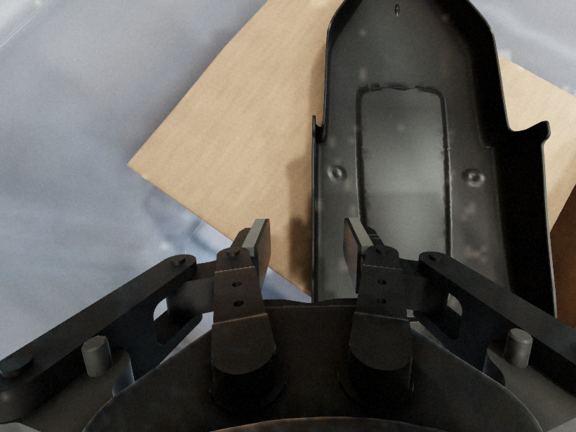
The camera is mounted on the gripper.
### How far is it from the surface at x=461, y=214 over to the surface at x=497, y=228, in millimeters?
about 25 millimeters

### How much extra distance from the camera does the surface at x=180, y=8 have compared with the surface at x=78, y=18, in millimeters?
about 48 millimeters

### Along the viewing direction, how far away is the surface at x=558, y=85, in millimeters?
about 257 millimeters

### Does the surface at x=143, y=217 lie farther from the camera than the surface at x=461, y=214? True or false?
true

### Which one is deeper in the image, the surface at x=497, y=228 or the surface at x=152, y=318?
the surface at x=497, y=228

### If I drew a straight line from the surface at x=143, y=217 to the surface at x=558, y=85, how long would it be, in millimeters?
about 446 millimeters

